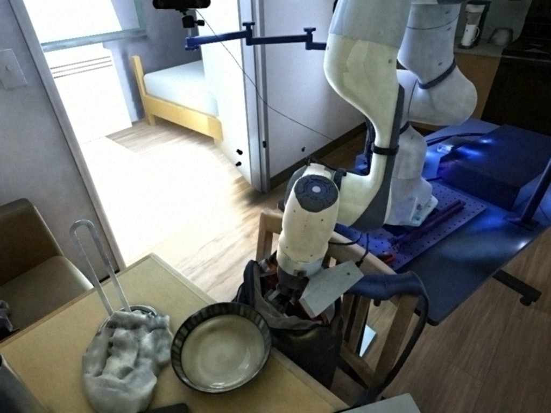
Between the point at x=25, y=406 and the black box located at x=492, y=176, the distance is 50 inches.
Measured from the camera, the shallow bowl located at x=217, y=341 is 29 inches away.
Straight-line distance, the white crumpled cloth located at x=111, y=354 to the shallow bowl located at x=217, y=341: 8 inches.
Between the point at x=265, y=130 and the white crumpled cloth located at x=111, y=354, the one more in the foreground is the white crumpled cloth located at x=111, y=354.
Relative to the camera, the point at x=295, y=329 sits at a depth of 28 inches.
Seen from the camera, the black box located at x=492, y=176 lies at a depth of 42 inches.
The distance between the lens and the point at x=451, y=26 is 25 inches.
